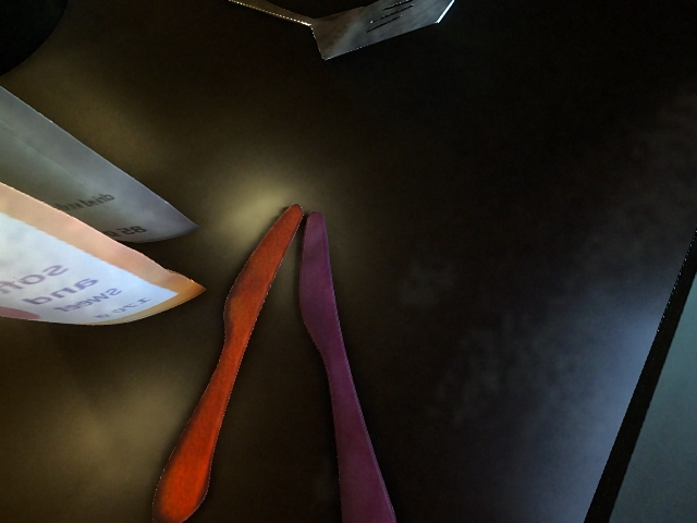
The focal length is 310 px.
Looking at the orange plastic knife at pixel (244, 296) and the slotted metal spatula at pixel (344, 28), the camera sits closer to the orange plastic knife.
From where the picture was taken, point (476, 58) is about 20 centimetres away.
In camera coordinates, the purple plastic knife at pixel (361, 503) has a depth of 14 centimetres.
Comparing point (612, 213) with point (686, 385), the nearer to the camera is point (612, 213).
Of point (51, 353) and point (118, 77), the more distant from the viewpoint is point (118, 77).
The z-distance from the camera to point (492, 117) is 19 centimetres.
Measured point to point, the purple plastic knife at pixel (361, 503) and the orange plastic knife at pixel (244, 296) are 12 centimetres apart.
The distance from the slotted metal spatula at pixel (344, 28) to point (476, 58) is 10 centimetres.
